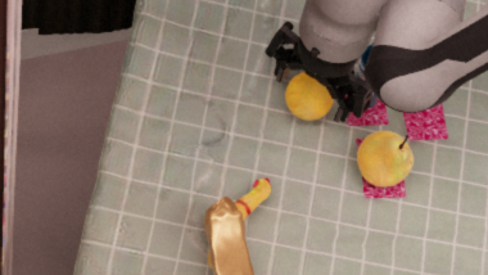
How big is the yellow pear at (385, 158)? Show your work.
Physical size ≈ 7.3 cm
Edges: (357, 158), (413, 158)
Size in pixels = 413 - 357 = 56 px
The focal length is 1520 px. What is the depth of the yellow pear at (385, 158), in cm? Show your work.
Depth = focal length × physical size / size in pixels = 1520 × 7.3 / 56 = 198.1 cm
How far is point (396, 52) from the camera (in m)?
1.683
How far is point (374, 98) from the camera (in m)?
2.003
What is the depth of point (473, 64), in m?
1.660
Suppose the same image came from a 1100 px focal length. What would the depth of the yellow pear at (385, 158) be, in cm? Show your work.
Depth = focal length × physical size / size in pixels = 1100 × 7.3 / 56 = 143.4 cm
